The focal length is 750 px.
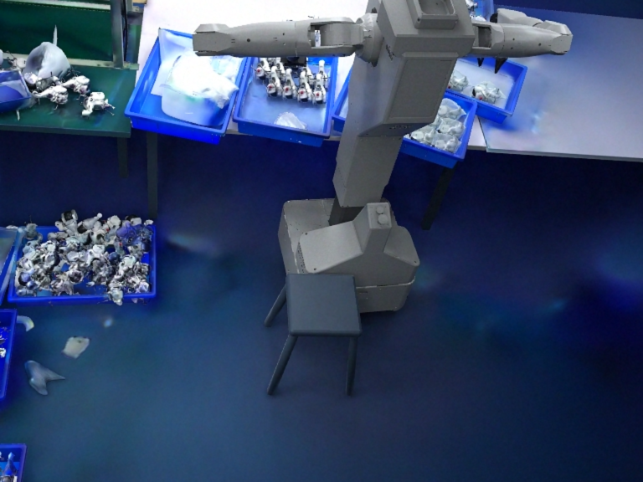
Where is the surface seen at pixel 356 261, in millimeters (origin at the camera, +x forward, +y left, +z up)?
(2919, -136, -80)

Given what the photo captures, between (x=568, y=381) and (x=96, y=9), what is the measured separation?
2629 mm

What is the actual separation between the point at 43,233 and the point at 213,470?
1275mm

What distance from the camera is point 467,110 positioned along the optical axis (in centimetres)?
319.4

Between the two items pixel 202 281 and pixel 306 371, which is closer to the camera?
pixel 306 371

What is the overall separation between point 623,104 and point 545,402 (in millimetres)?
1445

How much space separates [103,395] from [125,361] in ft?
0.531

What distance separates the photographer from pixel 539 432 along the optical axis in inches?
120.50

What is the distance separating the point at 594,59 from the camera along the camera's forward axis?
12.103 ft

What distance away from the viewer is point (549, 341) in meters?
3.361

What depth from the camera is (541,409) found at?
313.0cm

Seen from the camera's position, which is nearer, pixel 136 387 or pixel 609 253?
pixel 136 387

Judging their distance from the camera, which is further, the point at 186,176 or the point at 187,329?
the point at 186,176

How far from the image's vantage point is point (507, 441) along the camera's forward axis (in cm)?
301.0

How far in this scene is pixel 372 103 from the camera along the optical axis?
251.7 centimetres

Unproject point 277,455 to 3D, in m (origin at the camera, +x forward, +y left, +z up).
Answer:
(2.813, 0.166, -0.809)

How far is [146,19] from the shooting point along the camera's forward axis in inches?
130.00
